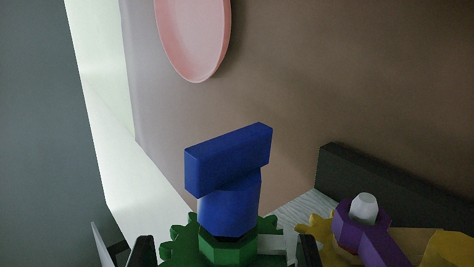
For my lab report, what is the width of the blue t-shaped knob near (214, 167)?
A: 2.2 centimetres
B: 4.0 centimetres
B
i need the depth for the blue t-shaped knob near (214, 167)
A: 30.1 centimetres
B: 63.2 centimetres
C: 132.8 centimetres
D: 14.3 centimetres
D
